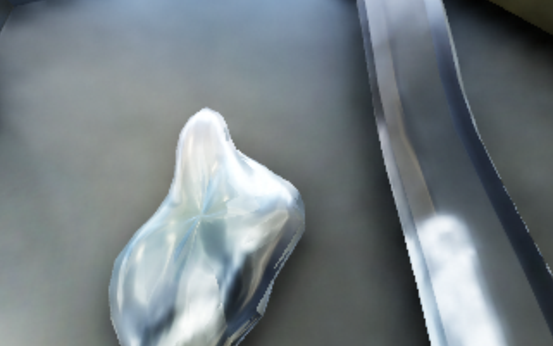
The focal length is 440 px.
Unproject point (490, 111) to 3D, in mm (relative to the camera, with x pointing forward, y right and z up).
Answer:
(101, 52, 15)

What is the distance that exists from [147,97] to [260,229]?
68 millimetres

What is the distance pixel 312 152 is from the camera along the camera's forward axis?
10.8 centimetres

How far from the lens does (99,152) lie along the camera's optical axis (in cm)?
12.7

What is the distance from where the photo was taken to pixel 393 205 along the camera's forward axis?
95 mm

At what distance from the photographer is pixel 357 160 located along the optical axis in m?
0.104

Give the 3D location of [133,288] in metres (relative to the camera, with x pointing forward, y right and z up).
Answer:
(0.088, -0.027, -0.021)

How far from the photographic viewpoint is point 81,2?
0.173m

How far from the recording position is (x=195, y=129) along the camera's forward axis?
0.342ft

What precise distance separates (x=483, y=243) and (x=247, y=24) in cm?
10.3

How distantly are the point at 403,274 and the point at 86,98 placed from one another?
10.9 cm

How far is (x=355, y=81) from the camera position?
11.7 cm

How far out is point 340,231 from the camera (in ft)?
0.314

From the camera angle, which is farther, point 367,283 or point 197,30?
point 197,30

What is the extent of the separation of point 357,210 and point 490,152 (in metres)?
0.033

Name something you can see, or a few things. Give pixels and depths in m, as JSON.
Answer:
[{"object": "crumpled foil", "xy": [198, 291], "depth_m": 0.086}]
